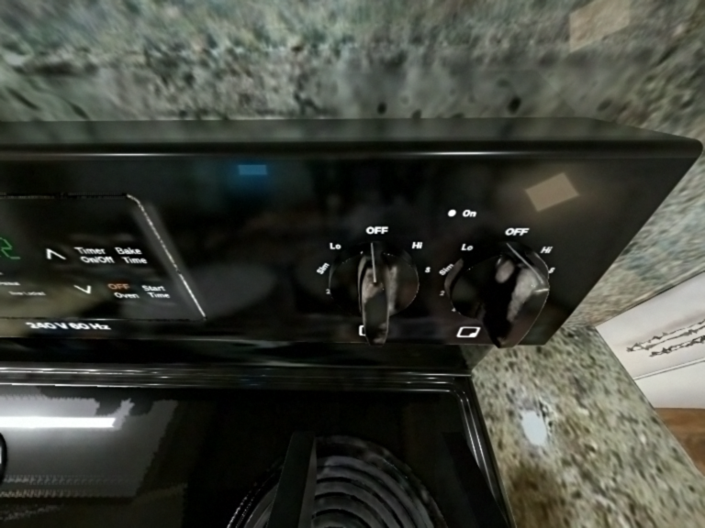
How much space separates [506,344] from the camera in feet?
0.392

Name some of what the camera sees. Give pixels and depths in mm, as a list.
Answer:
- burner (329,463): 234 mm
- range knob (509,274): 109 mm

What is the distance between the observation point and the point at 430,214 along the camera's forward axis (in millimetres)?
114

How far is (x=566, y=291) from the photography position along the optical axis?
0.463ft

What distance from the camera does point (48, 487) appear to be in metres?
0.239

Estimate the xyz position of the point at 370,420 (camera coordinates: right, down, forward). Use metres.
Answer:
(0.022, 0.192, 0.273)

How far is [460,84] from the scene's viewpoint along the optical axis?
13.7 centimetres

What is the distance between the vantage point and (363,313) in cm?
10.9

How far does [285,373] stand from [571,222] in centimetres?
32.0

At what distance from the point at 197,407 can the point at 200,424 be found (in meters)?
0.022

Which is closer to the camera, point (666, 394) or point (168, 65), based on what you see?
point (168, 65)

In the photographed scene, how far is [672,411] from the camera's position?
3.392ft

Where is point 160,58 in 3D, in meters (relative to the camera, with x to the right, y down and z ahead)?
(-0.111, -0.119, 0.128)

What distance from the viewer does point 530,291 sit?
9.8cm

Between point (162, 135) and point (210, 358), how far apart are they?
0.266m

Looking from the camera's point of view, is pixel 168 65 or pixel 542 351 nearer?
pixel 168 65

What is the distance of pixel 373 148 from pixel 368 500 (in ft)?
0.997

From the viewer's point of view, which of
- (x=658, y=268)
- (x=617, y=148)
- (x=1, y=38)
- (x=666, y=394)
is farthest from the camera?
(x=666, y=394)
